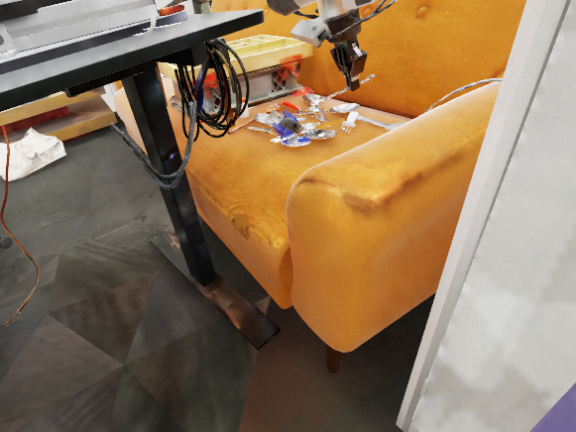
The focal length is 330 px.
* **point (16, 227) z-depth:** 53.6 inches
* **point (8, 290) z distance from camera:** 41.2 inches
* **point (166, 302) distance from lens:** 39.1 inches
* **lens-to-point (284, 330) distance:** 36.0 inches
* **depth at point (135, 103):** 25.0 inches
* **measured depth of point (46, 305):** 38.9 inches
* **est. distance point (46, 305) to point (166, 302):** 17.3 inches
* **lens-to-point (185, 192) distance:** 30.2 inches
